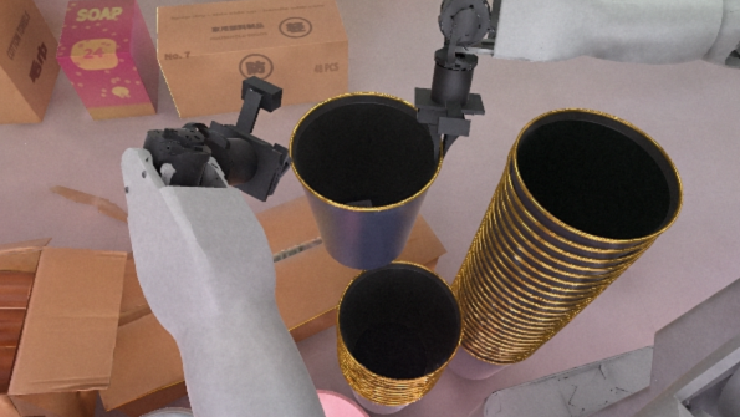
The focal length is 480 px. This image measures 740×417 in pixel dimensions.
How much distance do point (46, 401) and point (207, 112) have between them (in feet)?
3.57

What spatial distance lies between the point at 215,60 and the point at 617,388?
1514mm

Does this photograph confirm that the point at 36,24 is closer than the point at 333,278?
No

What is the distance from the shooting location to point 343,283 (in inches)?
50.03

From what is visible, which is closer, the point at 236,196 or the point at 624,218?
the point at 236,196

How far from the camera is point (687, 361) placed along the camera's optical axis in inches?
25.35

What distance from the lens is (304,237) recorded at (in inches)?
52.25

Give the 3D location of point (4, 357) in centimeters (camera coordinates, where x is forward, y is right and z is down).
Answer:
(105.6, -78.0, 32.0)

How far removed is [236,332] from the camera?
0.41 meters

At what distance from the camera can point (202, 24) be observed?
169.7 centimetres

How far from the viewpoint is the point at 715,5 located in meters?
0.59

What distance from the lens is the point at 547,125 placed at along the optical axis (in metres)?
0.76

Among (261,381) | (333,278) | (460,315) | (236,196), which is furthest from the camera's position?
(333,278)

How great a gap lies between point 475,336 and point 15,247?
1056 mm

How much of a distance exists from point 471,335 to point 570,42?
644 millimetres

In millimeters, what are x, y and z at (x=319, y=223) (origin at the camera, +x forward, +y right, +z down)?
(847, -88, 26)

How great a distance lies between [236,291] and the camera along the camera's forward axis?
42.8cm
